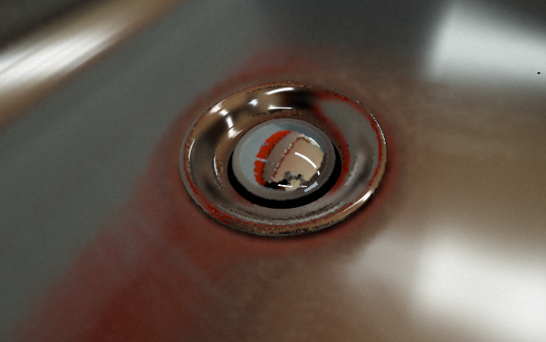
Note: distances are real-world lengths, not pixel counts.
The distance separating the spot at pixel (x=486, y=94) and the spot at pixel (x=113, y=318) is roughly 0.142m.
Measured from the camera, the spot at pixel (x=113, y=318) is 0.071m away.
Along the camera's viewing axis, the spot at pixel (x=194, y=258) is 0.079m out.
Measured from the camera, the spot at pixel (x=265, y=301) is 0.070m away.
